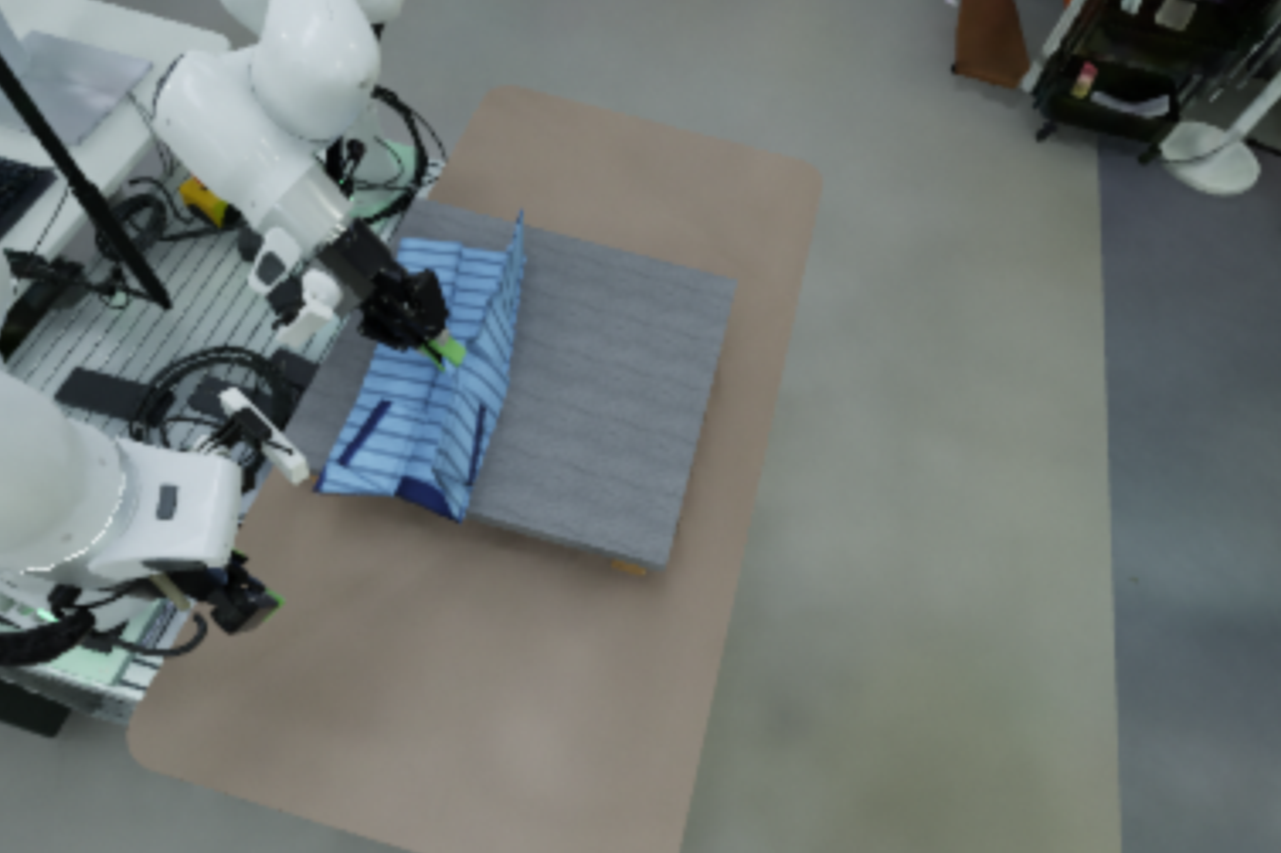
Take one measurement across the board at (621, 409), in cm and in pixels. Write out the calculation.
Real span: about 23.9 cm
Opposite edges: (510, 382), (699, 429)
Span in pixels = sqrt((699 - 510)^2 + (429 - 382)^2) = 195 px
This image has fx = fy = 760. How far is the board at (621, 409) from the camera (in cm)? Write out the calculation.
Depth = focal length * real span / span in pixels = 760 * 23.9 / 195 = 93.1 cm
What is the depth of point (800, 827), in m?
1.671
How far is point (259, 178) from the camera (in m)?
0.696
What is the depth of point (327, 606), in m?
0.876
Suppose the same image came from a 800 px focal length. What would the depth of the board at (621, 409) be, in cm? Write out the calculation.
Depth = focal length * real span / span in pixels = 800 * 23.9 / 195 = 98.1 cm
